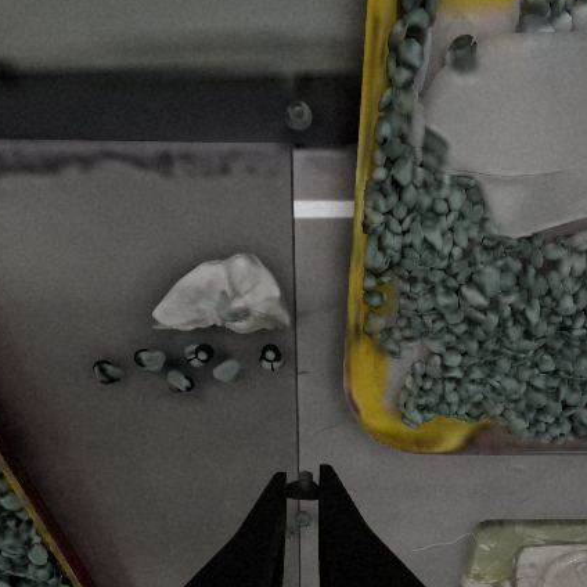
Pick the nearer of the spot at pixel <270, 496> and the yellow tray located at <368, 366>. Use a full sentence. Between the spot at pixel <270, 496> and the yellow tray located at <368, 366>, the lens is nearest to the spot at pixel <270, 496>.
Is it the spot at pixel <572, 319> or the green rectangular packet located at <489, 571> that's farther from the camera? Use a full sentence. Of the pair the spot at pixel <572, 319> and the green rectangular packet located at <489, 571>, the one farther out is the green rectangular packet located at <489, 571>.
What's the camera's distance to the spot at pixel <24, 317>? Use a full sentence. The camera sees the spot at pixel <24, 317> at a depth of 16.5 cm.
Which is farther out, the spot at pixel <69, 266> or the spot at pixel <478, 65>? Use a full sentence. Between the spot at pixel <69, 266> and the spot at pixel <478, 65>, the more distant from the lens is the spot at pixel <69, 266>.
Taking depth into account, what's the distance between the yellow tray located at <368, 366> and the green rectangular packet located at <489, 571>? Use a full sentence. The vector from the yellow tray located at <368, 366> to the green rectangular packet located at <489, 571> has a length of 14.8 cm.
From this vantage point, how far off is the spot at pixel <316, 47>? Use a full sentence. The spot at pixel <316, 47> sits 13.8 cm from the camera.
